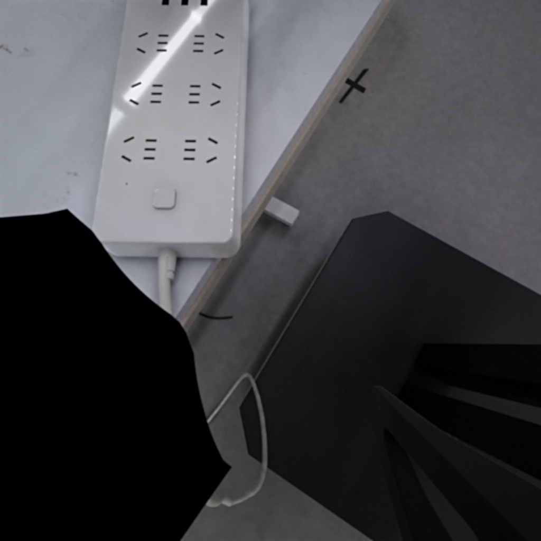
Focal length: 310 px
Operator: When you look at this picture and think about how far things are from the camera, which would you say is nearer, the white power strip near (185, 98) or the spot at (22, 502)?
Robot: The spot at (22, 502).
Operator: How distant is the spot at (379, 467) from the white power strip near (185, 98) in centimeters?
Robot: Around 68.7cm.
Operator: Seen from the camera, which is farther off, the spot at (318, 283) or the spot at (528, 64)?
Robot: The spot at (528, 64).
